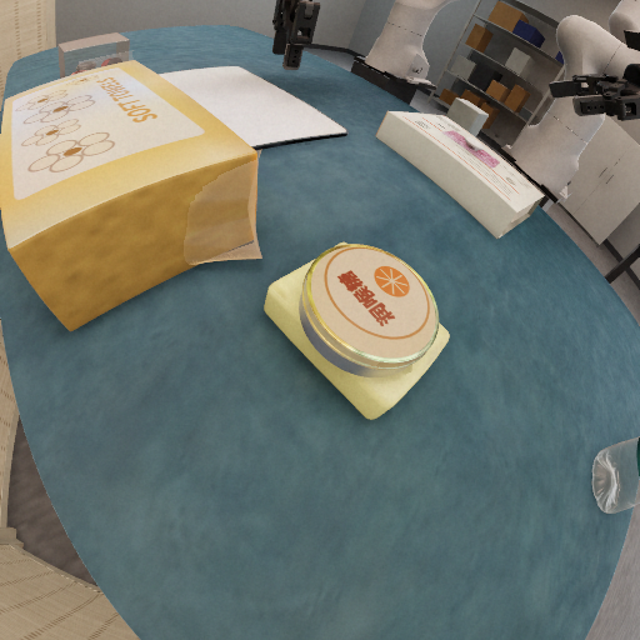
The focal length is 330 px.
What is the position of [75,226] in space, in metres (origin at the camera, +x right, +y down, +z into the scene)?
(-0.108, -0.041, 0.113)

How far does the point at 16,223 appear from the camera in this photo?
98 mm

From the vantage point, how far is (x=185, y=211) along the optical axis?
16.0 centimetres

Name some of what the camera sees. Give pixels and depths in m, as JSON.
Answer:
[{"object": "pink rectangle", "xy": [459, 138], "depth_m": 0.388}, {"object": "orange tissue pack", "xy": [144, 158], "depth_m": 0.139}, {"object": "round tin", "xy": [308, 330], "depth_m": 0.165}]

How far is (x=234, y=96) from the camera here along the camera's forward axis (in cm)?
35.6

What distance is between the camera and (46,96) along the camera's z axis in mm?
161

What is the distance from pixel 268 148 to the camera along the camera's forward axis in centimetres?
30.2

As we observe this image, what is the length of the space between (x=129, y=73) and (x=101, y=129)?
5.11 inches

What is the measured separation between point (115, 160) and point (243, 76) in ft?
1.347

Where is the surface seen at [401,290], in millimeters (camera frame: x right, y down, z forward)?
(45, -16, 177)

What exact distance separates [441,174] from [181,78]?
1.307ft

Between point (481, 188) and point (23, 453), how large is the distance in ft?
3.782

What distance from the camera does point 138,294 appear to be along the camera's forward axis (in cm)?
17.7

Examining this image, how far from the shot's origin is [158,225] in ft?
0.499

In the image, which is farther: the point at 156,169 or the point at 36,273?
the point at 156,169

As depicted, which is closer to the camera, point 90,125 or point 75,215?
point 75,215

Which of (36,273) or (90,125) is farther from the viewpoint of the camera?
(90,125)

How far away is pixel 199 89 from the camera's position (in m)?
0.351
